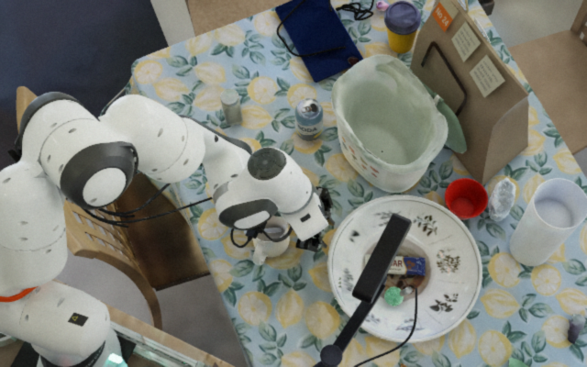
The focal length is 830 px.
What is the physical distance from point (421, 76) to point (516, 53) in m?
0.60

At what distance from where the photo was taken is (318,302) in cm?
183.6

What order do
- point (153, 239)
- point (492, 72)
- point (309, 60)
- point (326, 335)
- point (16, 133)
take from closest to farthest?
point (492, 72) → point (326, 335) → point (309, 60) → point (153, 239) → point (16, 133)

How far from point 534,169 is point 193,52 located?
35.00 inches

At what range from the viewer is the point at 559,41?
2.42 meters

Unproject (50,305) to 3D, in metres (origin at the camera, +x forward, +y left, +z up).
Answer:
(1.360, 0.398, -0.201)

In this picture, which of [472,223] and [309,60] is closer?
[472,223]

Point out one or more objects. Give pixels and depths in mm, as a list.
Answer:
- wrapped bar (417, 269): 1829 mm
- red cup (466, 191): 1897 mm
- dark blue rectangular slab (306, 32): 2107 mm
- bin (402, 103): 1864 mm

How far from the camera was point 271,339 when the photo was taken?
180.7 cm

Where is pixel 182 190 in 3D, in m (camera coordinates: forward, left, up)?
(1.958, 0.261, -0.016)

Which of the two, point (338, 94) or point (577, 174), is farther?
point (577, 174)

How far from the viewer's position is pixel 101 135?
1217 millimetres

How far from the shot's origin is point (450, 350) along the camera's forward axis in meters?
1.78

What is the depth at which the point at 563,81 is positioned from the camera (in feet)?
7.75

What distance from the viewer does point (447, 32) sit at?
1758 millimetres

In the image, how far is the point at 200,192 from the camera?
6.405ft

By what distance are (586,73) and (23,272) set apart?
1721 mm

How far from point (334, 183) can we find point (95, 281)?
1066 millimetres
